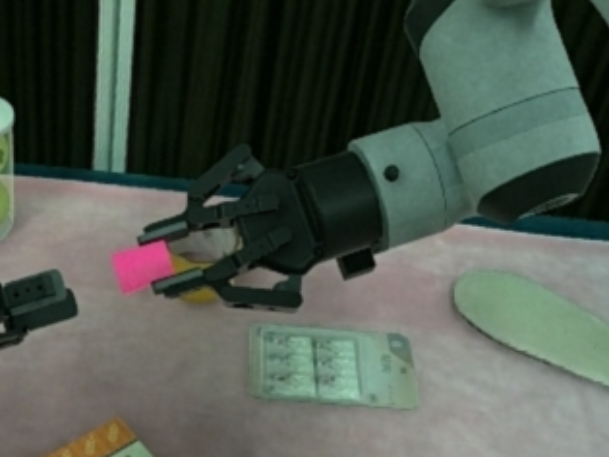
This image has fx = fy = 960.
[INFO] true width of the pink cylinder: 28 millimeters
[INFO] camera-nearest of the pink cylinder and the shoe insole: the pink cylinder
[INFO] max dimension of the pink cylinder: 40 millimeters
